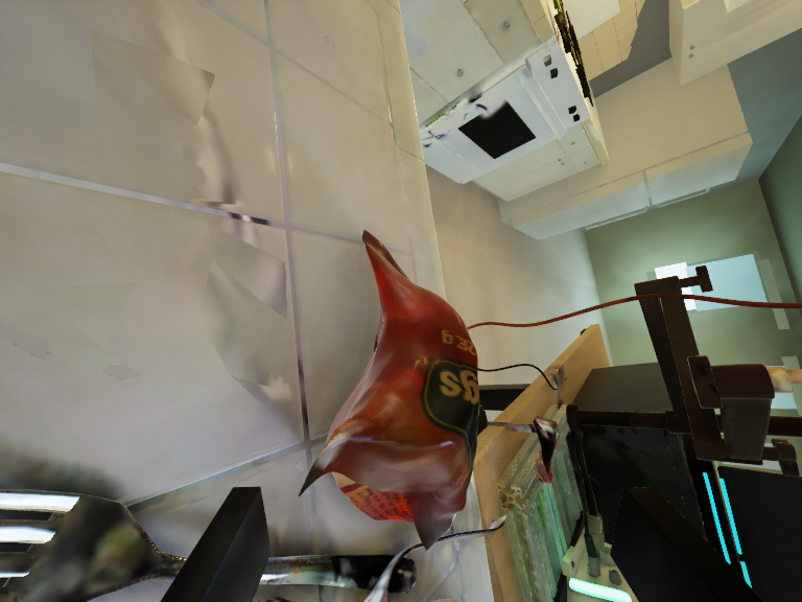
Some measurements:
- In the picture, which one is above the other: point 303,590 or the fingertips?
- The fingertips appear above point 303,590 in the picture.
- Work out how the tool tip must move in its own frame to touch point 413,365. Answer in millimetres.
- Using the gripper's own axes, the move from the fingertips to point 413,365 is 5 millimetres to the left, 14 millimetres up and 43 millimetres forward.
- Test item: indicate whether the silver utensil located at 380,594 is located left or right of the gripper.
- With respect to the fingers, the silver utensil located at 380,594 is located on the left.
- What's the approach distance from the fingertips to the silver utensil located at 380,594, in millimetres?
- Projected onto the approach axis, the distance from the fingertips to the silver utensil located at 380,594 comes to 37 millimetres.
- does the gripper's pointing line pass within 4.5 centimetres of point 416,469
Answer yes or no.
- Yes
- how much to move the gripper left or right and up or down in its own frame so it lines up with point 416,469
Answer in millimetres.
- Aligning the claw with point 416,469 in gripper coordinates takes 4 millimetres to the left and 19 millimetres down.
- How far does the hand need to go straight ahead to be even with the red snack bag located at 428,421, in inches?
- Ignoring sideways offset, the red snack bag located at 428,421 is ahead of the fingertips along the gripper's axis by 0.8 inches.
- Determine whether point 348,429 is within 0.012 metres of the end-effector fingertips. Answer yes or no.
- No
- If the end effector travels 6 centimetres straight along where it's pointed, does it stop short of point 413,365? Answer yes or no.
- No
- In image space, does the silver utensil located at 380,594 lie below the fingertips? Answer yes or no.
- Yes.
